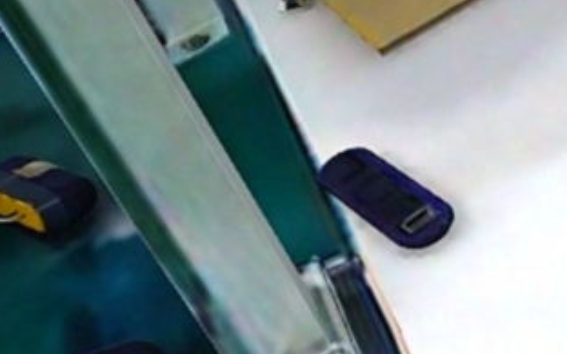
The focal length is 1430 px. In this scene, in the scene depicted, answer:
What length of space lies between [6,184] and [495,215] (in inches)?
12.74

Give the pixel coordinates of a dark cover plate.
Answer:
[348, 184]

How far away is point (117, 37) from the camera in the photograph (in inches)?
18.22

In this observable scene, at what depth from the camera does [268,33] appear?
78.7 centimetres

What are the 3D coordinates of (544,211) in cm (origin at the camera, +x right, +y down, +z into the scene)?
(10.1, 1.3, 55.4)

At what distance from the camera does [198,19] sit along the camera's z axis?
823 millimetres

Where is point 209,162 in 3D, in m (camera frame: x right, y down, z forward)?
(-0.025, -0.005, 0.489)

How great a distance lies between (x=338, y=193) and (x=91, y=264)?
0.580 feet

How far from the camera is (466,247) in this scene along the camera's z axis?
0.558 m

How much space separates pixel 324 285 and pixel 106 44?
0.507 feet

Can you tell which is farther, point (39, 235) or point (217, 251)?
point (39, 235)

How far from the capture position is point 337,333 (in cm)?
54.1

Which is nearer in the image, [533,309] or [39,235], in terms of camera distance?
[533,309]

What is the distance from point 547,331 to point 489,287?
0.039m

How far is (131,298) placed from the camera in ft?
2.286

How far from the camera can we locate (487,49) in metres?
0.670

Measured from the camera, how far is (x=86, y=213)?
76.9 cm
